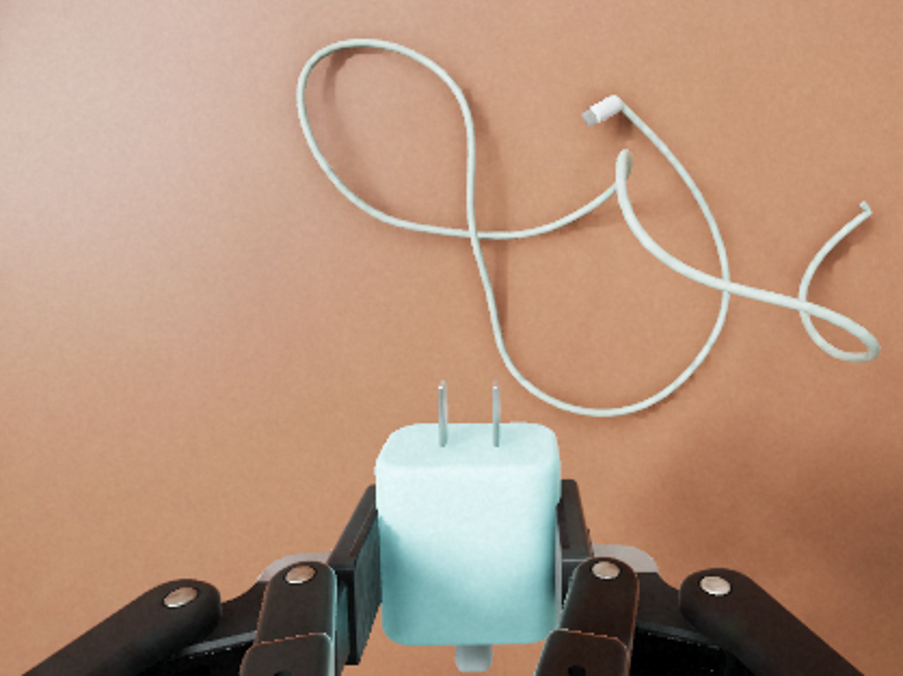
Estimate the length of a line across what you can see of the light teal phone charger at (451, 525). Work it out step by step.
Physical size ≈ 4.0 cm
Opposite edges: (378, 525), (555, 525)
Size in the image = 555 − 378 = 177 px
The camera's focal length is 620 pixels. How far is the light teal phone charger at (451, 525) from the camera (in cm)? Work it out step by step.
Distance from the camera = focal length × physical size ÷ size in the image = 620 × 4.0 ÷ 177 = 14.0 cm
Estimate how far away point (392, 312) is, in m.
0.299
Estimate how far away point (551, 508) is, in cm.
13.8
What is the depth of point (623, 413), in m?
0.302
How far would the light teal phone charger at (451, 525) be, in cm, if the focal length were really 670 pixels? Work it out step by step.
Distance from the camera = focal length × physical size ÷ size in the image = 670 × 4.0 ÷ 177 = 15.1 cm
